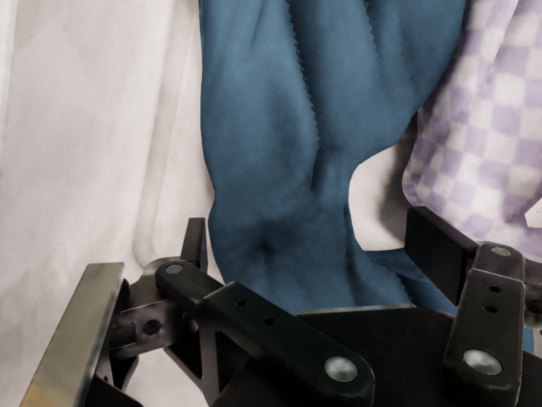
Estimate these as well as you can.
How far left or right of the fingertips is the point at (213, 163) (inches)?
1.6 in to the left
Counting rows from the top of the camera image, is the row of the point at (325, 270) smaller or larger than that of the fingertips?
larger
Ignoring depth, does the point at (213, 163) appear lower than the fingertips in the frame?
no
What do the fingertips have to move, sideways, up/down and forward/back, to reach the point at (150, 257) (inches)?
3.4 in to the left; 2.5 in down; 3.2 in forward
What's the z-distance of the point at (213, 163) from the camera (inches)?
8.2 in
